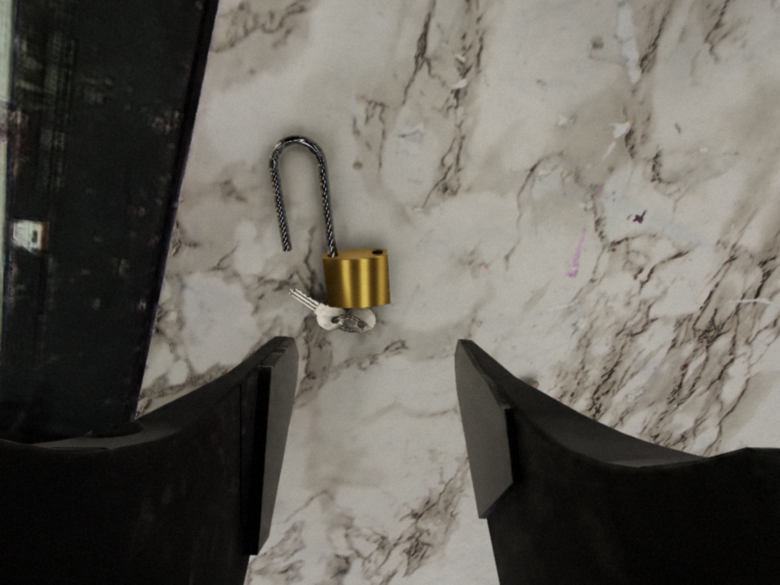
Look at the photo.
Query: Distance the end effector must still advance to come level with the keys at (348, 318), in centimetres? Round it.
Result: 4 cm
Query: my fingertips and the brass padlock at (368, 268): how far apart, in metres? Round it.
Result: 0.05 m
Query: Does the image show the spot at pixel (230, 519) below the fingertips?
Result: Yes
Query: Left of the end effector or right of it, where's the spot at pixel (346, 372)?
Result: Left
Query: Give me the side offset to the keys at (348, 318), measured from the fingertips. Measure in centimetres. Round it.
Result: Left by 1 cm
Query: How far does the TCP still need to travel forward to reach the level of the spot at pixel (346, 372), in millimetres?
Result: 34 mm
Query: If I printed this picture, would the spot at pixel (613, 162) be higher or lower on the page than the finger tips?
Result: Higher
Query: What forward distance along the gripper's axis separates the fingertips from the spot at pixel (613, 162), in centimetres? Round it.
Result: 9 cm
